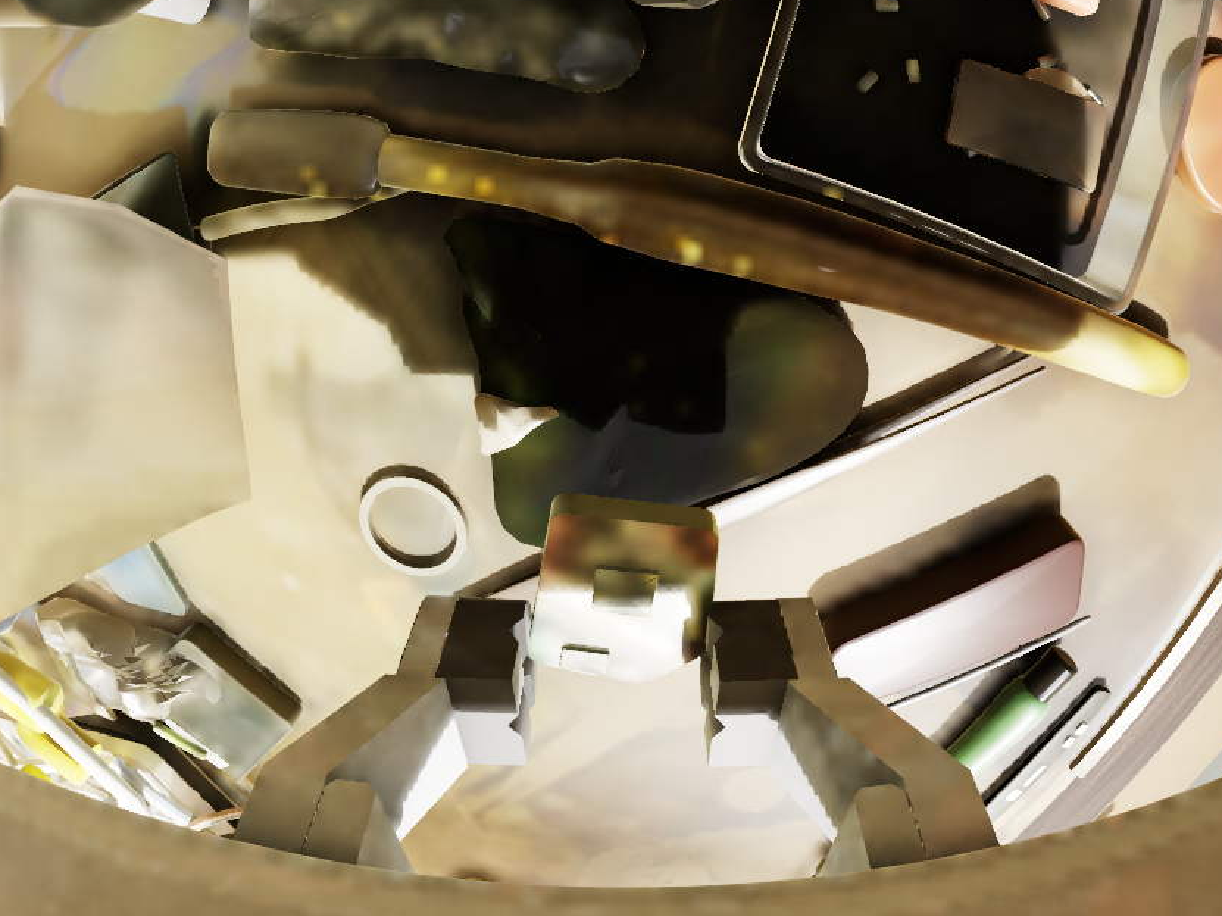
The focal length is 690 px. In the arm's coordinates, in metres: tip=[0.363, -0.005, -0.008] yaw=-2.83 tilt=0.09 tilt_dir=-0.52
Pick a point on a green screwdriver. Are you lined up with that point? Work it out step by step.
Green screwdriver: at (996, 719)
Where the gripper would land: (632, 511)
Error right in the image ≈ 0.089 m
Error up in the image ≈ -0.057 m
Image right, in the arm's axes = (cos(yaw), sin(yaw)) = (cos(-2.83), sin(-2.83)) = (-0.952, -0.307)
Image up, in the arm's axes = (-sin(yaw), cos(yaw)) = (0.307, -0.952)
Move = error right × image right + error up × image up = 0.089 × (-0.952, -0.307) + (-0.057) × (0.307, -0.952) = (-0.102, 0.027) m
Target = tip + move = (0.363, -0.005) + (-0.102, 0.027) = (0.261, 0.022) m
Length of the move = √((-0.102)² + 0.027²) = 0.106 m
Lined up (within 0.02 m)? 0.106 ≥ 0.02, so no
